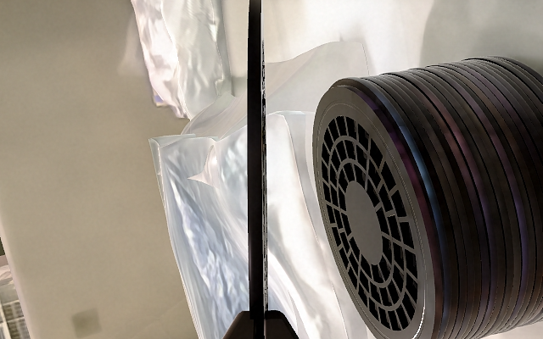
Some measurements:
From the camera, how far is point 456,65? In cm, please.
About 22.0cm.

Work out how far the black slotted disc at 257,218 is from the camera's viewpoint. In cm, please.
The black slotted disc at 257,218 sits about 10.4cm away.

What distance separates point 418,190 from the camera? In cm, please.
About 18.4cm.

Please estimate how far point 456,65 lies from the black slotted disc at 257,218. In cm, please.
approx 14.0cm

